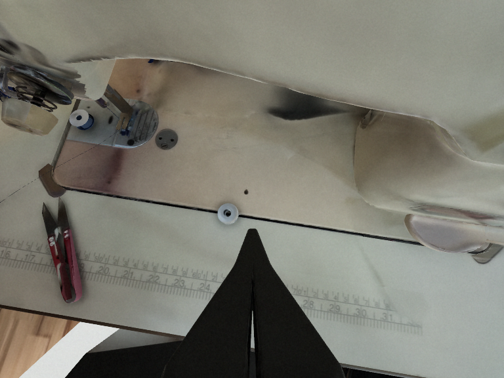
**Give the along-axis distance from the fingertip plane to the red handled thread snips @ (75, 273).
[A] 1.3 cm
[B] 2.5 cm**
B

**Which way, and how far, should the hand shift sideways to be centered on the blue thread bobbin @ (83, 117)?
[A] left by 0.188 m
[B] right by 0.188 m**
A

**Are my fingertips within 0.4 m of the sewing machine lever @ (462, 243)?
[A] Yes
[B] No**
A

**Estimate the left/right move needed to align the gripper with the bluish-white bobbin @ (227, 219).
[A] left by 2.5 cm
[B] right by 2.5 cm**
A

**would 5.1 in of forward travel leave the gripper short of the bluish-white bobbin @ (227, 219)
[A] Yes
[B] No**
B

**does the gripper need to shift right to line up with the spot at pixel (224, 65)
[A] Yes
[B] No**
B

